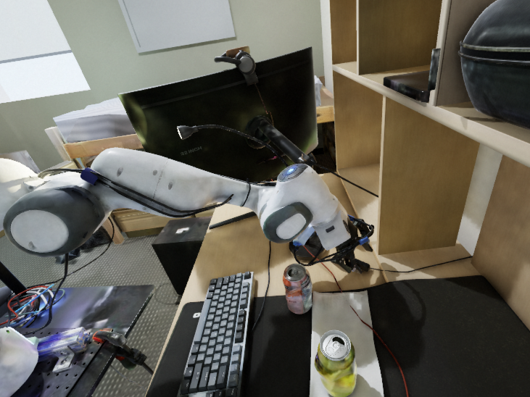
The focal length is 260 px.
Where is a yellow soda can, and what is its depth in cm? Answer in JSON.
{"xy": [338, 348], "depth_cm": 44.6}
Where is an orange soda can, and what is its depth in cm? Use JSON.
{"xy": [299, 299], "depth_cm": 61.9}
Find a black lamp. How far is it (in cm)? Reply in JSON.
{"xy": [190, 130], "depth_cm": 63.3}
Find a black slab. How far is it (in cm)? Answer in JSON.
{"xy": [399, 84], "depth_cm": 44.3}
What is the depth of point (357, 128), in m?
1.178
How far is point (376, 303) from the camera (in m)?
0.636
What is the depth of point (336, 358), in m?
0.434
